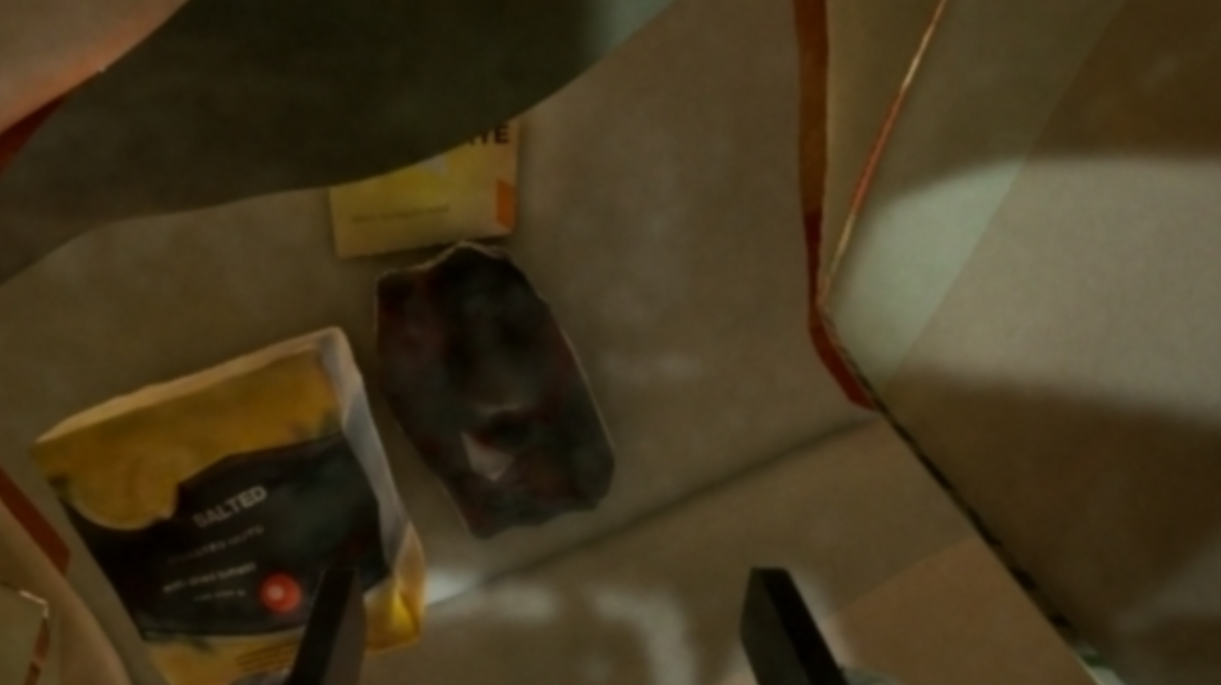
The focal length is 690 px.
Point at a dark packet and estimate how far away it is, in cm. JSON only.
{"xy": [508, 431], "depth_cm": 36.8}
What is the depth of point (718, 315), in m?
0.402
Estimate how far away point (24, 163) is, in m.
0.088
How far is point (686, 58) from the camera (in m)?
0.344
